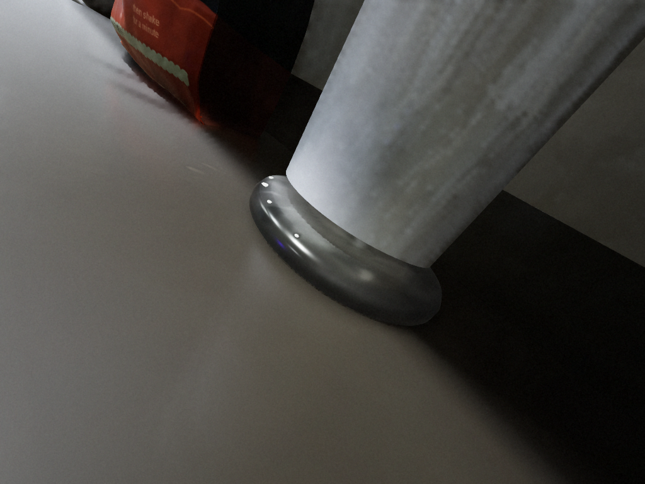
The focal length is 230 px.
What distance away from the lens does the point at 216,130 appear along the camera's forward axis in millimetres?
261

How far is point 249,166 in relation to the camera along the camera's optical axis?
0.22 metres

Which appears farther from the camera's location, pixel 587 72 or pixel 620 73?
pixel 620 73

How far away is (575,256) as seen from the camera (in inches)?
8.06

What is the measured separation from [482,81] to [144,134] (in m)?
0.20

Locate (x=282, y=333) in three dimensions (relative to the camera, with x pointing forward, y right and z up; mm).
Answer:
(86, -15, -34)

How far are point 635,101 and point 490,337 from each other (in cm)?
23.3

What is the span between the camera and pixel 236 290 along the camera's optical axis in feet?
0.30

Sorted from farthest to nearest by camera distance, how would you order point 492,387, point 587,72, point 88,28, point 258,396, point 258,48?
point 88,28 > point 258,48 > point 492,387 > point 587,72 > point 258,396

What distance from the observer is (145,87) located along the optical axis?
0.837 ft

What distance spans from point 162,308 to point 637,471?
0.26m

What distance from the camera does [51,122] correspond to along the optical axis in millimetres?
118

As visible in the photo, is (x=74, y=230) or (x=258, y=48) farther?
(x=258, y=48)

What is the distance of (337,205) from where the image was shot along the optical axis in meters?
0.12

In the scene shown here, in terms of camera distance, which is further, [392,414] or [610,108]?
[610,108]

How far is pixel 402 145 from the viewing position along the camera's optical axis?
104 millimetres

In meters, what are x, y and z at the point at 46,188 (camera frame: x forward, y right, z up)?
(0.085, -0.103, 0.020)

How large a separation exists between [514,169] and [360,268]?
9.3 centimetres

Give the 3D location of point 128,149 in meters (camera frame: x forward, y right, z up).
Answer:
(0.135, -0.115, 0.055)

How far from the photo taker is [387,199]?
11.5 centimetres

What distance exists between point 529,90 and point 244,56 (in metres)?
0.28

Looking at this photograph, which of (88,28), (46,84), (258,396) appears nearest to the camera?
(258,396)

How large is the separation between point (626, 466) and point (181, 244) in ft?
0.88
